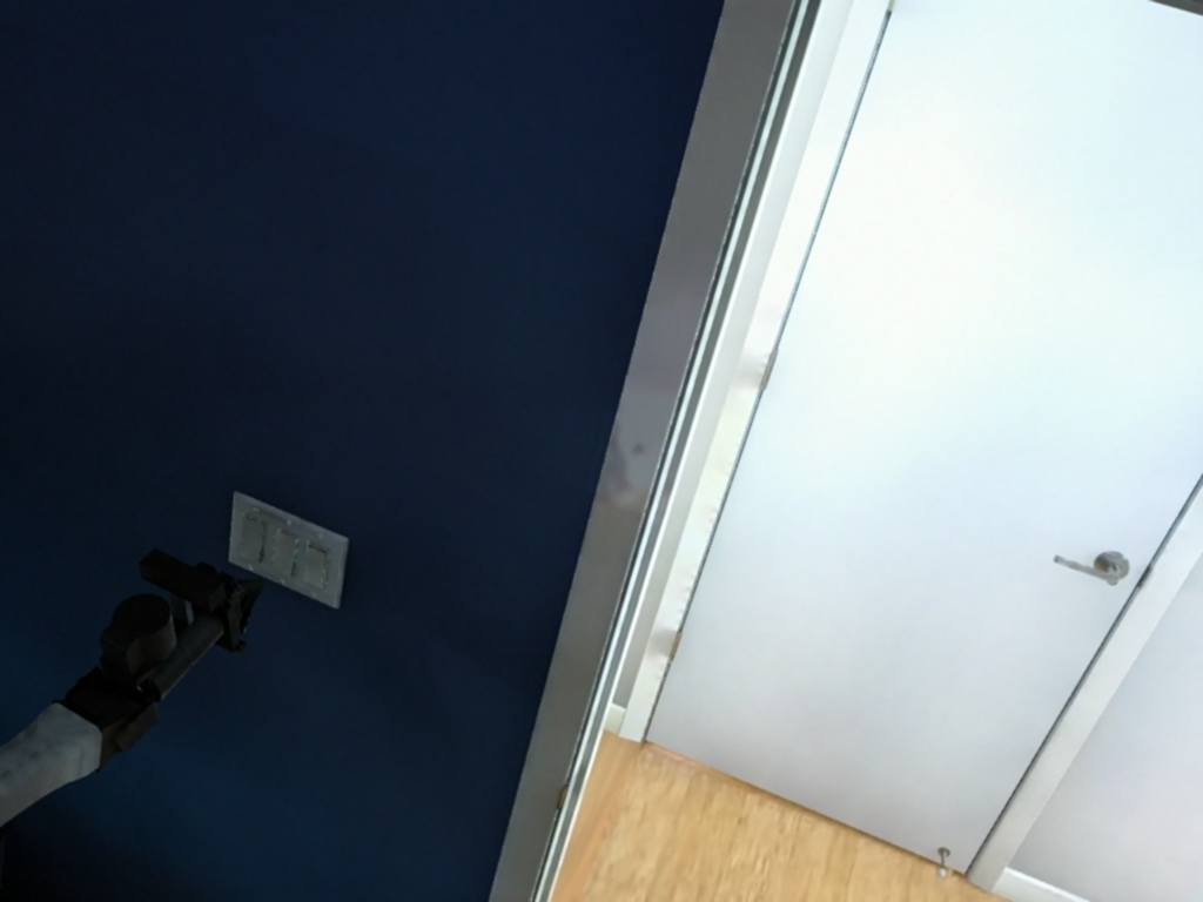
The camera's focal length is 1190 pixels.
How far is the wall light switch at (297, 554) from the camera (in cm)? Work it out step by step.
Real size ~ 16.2 cm
Opposite edges: (231, 526), (344, 574)
Apparent size = sqrt((344 - 231)**2 + (574 - 526)**2) = 123 px
Depth = focal length * real size / apparent size = 1190 * 16.2 / 123 = 156.7 cm
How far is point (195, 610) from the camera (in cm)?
131.0
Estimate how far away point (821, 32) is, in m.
2.076
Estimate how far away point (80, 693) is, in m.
1.219
